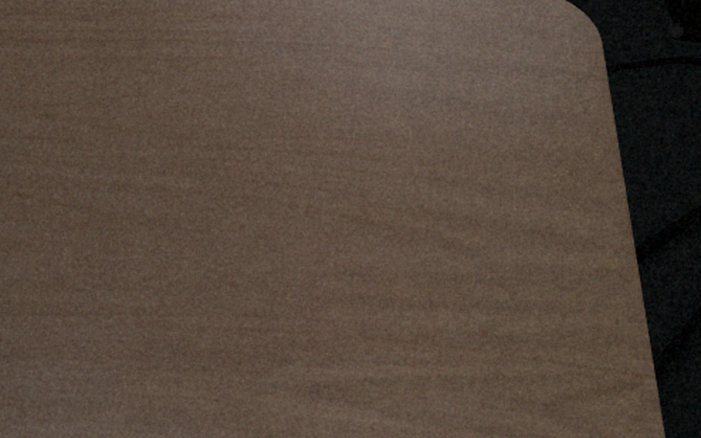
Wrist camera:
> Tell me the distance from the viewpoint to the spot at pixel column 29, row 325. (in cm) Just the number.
29.4
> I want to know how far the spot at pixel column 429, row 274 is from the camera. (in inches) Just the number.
12.8
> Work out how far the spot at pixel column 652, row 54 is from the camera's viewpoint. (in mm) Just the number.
1276
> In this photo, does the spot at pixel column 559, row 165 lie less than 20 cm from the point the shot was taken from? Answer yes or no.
no
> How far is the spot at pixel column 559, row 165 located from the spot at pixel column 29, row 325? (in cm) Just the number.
18.2
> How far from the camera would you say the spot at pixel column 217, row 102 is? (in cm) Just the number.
34.6
